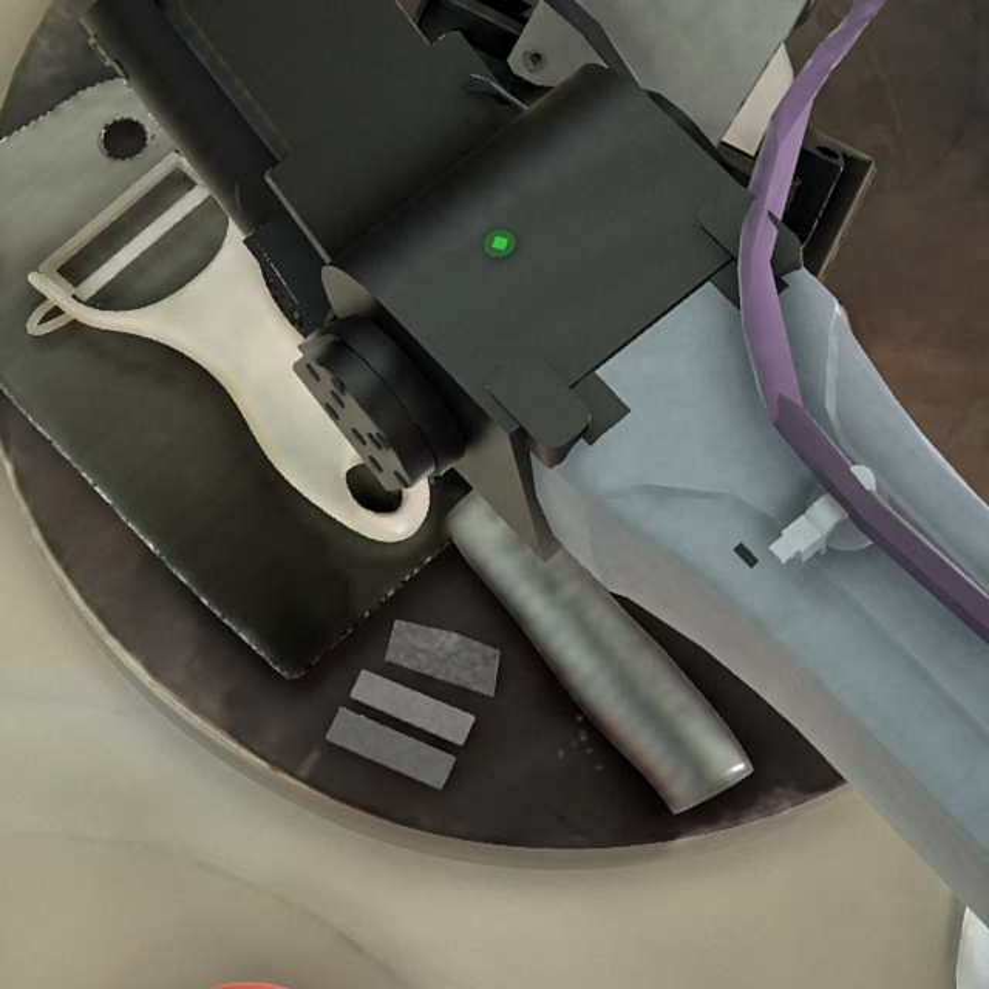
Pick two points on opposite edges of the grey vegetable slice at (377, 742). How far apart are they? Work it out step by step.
Real size ≈ 3.3 cm
Edge pixels: (332, 722), (448, 774)
Apparent size = √((448 − 332)² + (774 − 722)²) = 127 px
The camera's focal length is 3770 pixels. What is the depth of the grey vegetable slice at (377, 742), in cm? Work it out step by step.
Depth = focal length × real size / apparent size = 3770 × 3.3 / 127 = 98.0 cm
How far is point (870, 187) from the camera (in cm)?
103.3
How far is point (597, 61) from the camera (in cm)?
86.1
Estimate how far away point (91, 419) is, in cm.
100.7
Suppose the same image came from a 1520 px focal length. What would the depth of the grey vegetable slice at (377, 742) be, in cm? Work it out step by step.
Depth = focal length × real size / apparent size = 1520 × 3.3 / 127 = 39.5 cm
